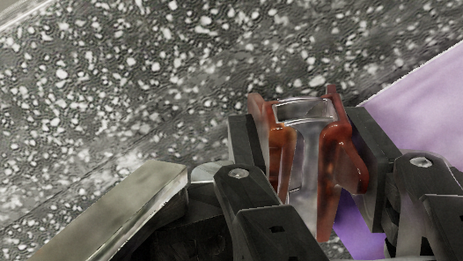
> Quick sanity check: is the spot at 383,60 closer than 1.5 centimetres to the end effector tips?
No
> Quick sanity check: is the spot at 22,209 closer than 20 centimetres to the end effector tips?
Yes
